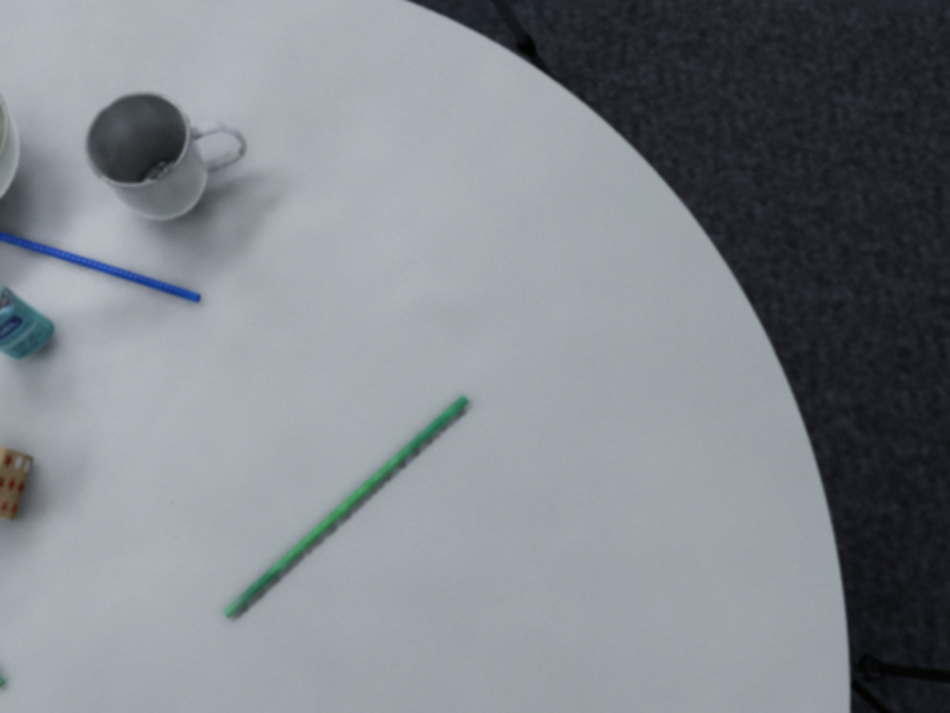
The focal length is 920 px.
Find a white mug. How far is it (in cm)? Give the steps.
Location: (146, 140)
Edges: (115, 99), (203, 190)
Apparent size = sqrt((203 - 115)**2 + (190 - 99)**2) = 127 px
Real size ~ 10.7 cm
Depth = focal length * real size / apparent size = 920 * 10.7 / 127 = 77.5 cm
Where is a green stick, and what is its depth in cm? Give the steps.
Location: (342, 506)
Edges: (225, 614), (465, 398)
Apparent size = sqrt((465 - 225)**2 + (614 - 398)**2) = 323 px
Real size ~ 25.7 cm
Depth = focal length * real size / apparent size = 920 * 25.7 / 323 = 73.2 cm
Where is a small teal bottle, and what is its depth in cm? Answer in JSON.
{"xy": [2, 330], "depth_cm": 74.8}
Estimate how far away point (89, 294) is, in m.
0.828
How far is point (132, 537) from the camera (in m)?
0.753
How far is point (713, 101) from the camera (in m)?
1.660
